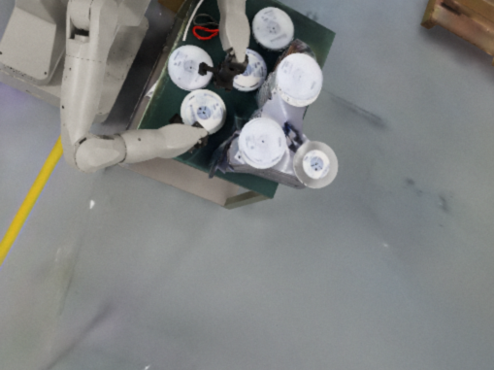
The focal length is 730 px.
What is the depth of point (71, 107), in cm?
211.2
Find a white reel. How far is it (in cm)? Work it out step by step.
Pixel: (278, 40)
Endpoints: (273, 7), (273, 50)
Span in the image = 50 - 7 = 43 px
True span ~ 17.7 cm
Depth = focal length * true span / span in the image = 730 * 17.7 / 43 = 300.5 cm
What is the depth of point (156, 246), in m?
3.368
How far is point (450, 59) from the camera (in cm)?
411.7
